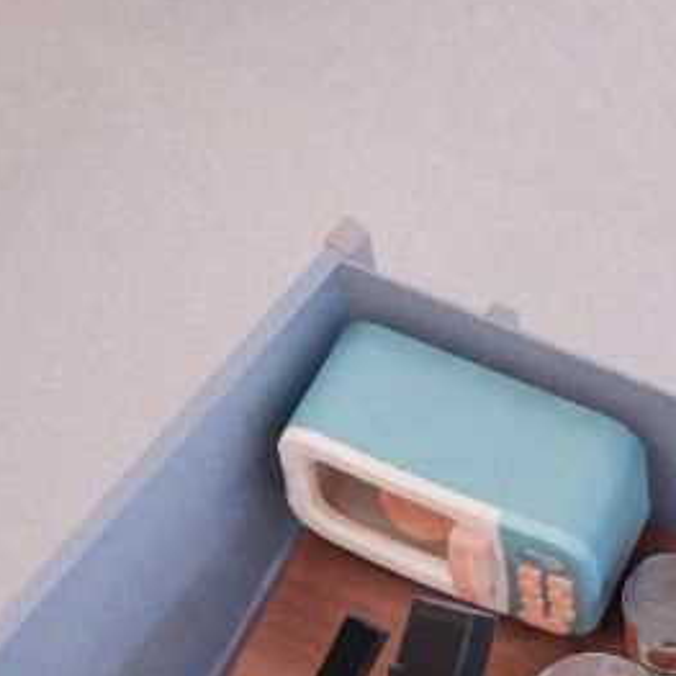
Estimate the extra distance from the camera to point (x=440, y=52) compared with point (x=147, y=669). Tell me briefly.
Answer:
About 3.2 ft further away.
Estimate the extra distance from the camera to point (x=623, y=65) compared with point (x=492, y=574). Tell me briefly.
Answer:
About 3.5 ft further away.
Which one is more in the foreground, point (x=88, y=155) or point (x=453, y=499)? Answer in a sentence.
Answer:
Pretty sure it's point (x=453, y=499).
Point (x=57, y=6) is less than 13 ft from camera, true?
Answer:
No.
